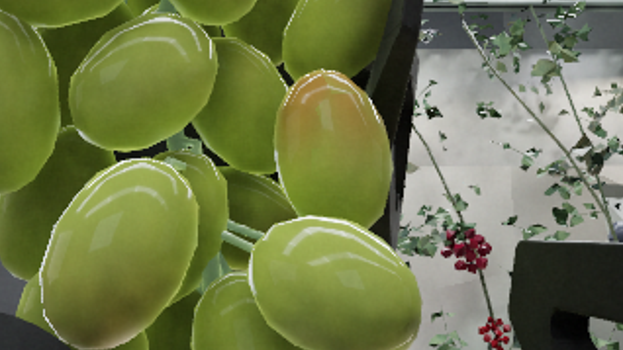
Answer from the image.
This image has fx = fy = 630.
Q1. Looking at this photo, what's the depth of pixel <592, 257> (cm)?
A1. 8.7 cm

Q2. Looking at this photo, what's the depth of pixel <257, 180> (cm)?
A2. 11.8 cm

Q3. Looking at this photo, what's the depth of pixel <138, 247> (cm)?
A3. 7.8 cm

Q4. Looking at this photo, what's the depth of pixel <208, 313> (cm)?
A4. 9.8 cm

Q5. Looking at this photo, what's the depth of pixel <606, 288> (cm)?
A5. 8.5 cm

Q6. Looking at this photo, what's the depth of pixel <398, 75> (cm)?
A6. 11.3 cm

